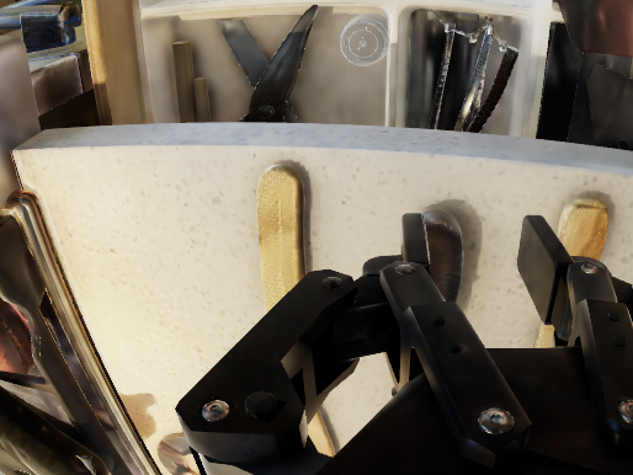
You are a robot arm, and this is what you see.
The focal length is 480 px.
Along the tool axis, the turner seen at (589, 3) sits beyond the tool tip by 0.15m.
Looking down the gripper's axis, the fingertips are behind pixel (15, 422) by 0.03m.
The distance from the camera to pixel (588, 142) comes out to 0.35m.
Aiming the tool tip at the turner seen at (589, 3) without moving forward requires 0.10m right and 0.10m up.
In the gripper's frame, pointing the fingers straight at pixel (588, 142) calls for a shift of 0.13m right and 0.01m down.
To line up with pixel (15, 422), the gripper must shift left.
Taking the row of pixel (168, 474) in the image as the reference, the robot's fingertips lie above it.
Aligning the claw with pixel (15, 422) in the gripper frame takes 0.31m left and 0.17m down.
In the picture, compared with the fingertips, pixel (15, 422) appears lower.
